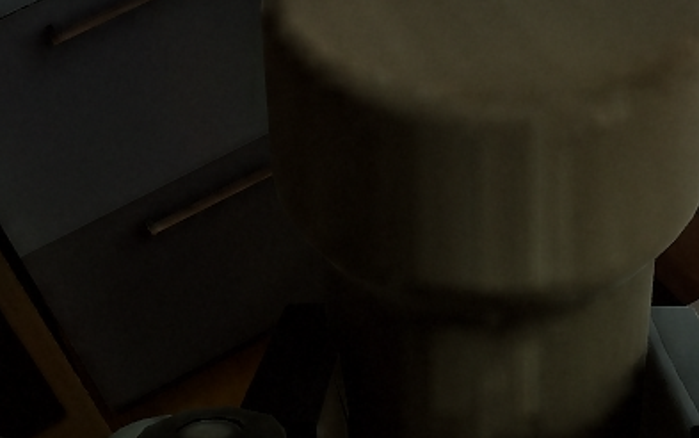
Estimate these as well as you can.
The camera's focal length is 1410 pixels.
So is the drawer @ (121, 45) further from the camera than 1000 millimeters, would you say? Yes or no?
Yes
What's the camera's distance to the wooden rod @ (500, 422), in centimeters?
Approx. 13.0 centimeters
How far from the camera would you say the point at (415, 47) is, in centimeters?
Approx. 11.2 centimeters
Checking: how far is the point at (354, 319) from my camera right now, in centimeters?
Approx. 13.1 centimeters
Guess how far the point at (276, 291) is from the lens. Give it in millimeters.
Approx. 2024 millimeters
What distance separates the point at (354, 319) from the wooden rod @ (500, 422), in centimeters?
Approx. 1.7 centimeters
